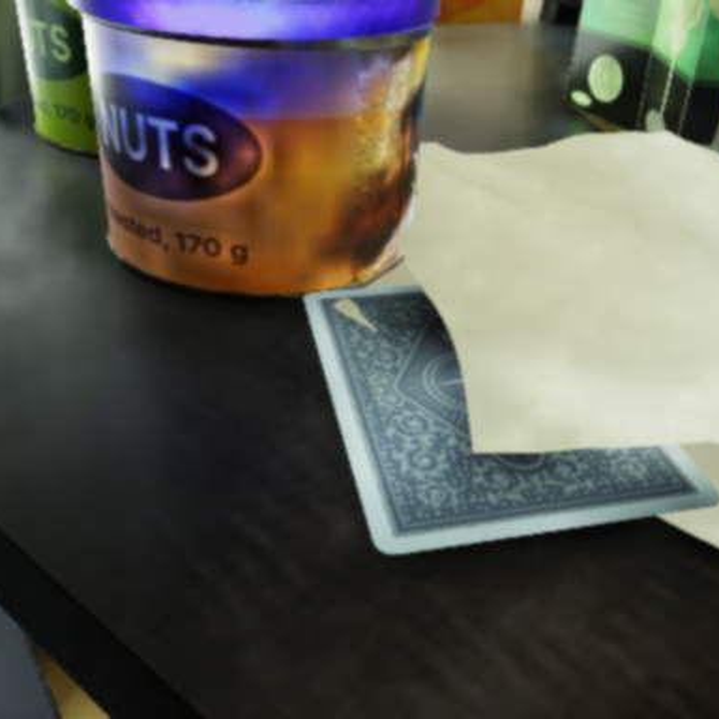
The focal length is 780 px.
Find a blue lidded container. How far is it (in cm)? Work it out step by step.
Position in the image: (195, 205)
Endpoints: (101, 156), (417, 163)
Apparent span = sqrt((417 - 101)**2 + (163 - 156)**2) = 316 px
True span ~ 7.7 cm
Distance = focal length * true span / apparent span = 780 * 7.7 / 316 = 19.0 cm
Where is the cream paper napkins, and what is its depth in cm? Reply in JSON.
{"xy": [663, 225], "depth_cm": 23.5}
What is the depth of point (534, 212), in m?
0.230
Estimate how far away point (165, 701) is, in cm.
10.3
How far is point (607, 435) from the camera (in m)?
0.142
